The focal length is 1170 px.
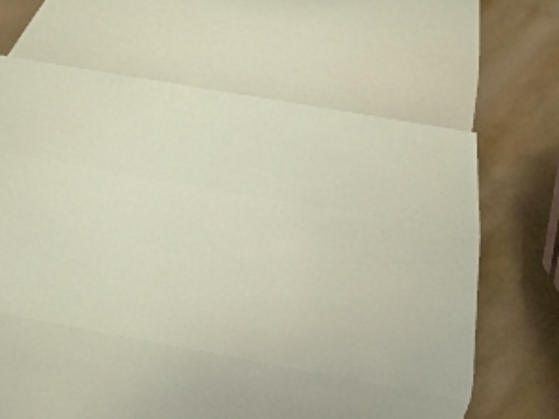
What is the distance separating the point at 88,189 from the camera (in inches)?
4.43

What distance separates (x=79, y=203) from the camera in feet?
0.367

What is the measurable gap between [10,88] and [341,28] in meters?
0.040

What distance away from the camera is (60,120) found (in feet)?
0.384

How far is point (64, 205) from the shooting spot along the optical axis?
0.112 m

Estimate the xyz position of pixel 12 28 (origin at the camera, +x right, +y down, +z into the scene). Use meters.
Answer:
(-0.032, -0.021, 0.136)

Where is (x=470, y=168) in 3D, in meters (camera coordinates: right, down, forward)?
(0.019, -0.004, 0.116)

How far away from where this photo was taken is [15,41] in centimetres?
13.5

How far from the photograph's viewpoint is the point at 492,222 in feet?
0.402

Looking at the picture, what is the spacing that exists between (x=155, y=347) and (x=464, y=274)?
2.9 centimetres

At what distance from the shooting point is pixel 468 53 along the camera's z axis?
134mm

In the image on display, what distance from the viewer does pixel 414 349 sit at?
0.106 metres

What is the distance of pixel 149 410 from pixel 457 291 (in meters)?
0.030

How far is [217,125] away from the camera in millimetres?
118

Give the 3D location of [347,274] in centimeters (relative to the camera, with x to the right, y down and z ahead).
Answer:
(0.6, 0.6, 10.9)
